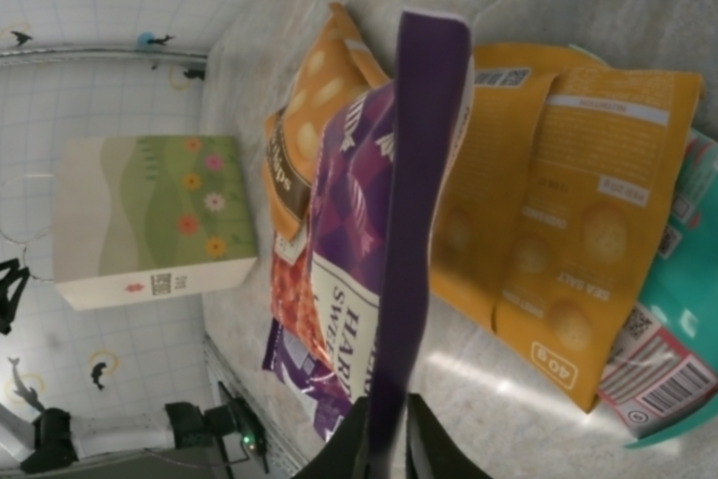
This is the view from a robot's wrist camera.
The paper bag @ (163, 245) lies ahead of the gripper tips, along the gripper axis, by 0.258 m.
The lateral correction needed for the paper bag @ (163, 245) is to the left.
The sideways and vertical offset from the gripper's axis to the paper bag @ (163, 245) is 0.267 m left and 0.029 m down.
